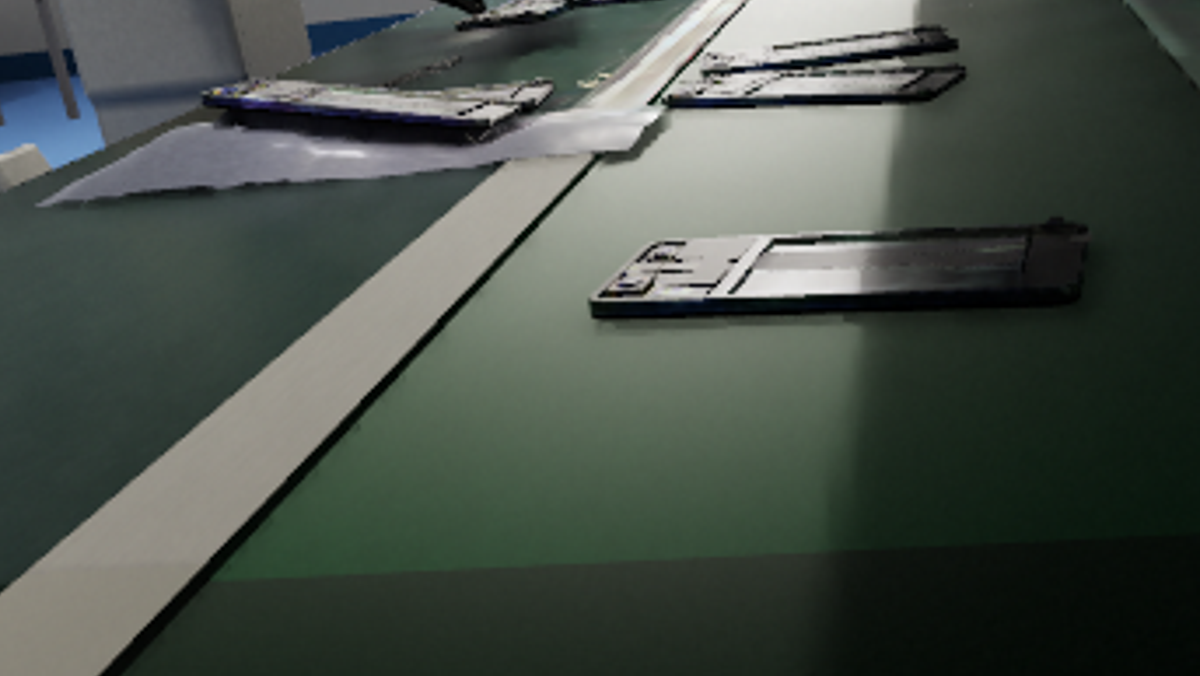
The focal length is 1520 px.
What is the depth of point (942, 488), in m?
0.36
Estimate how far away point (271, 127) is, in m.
0.84
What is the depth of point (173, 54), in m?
1.37
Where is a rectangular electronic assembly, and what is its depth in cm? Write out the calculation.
Location: (683, 278)
Opposite edges: (609, 277), (1084, 261)
Size in pixels = √((1084 - 609)² + (277 - 261)²) = 475 px
Physical size ≈ 16.1 cm
Distance = focal length · physical size / size in pixels = 1520 · 16.1 / 475 = 51.5 cm
